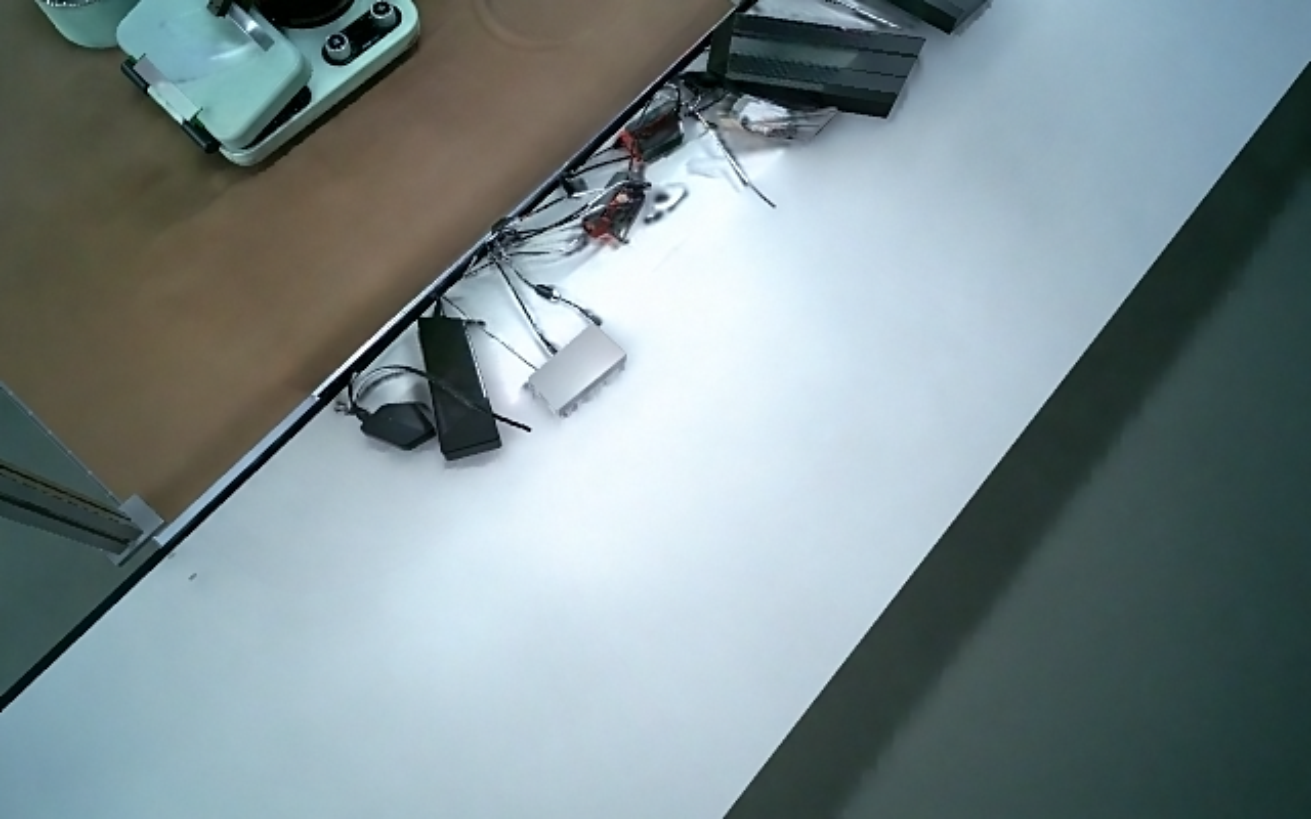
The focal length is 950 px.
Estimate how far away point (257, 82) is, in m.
1.289
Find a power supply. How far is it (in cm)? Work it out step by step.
Location: (871, 91)
Edge pixels: (709, 50), (907, 78)
Apparent size = √((907 - 709)² + (78 - 50)²) = 200 px
Real size ≈ 30.6 cm
Depth = focal length × real size / apparent size = 950 × 30.6 / 200 = 145.3 cm
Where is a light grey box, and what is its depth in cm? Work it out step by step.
Location: (564, 383)
Edge pixels: (540, 400), (611, 340)
Apparent size = √((611 - 540)² + (400 - 340)²) = 93 px
Real size ≈ 12.8 cm
Depth = focal length × real size / apparent size = 950 × 12.8 / 93 = 130.8 cm
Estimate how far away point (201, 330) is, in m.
1.295
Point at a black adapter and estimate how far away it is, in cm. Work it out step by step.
Location: (398, 420)
Edge pixels: (380, 407), (413, 448)
Apparent size = √((413 - 380)² + (448 - 407)²) = 53 px
Real size ≈ 7.0 cm
Depth = focal length × real size / apparent size = 950 × 7.0 / 53 = 125.5 cm
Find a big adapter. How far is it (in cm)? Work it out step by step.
Location: (472, 428)
Edge pixels: (437, 317), (473, 454)
Apparent size = √((473 - 437)² + (454 - 317)²) = 142 px
Real size ≈ 19.5 cm
Depth = focal length × real size / apparent size = 950 × 19.5 / 142 = 130.5 cm
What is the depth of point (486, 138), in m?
1.414
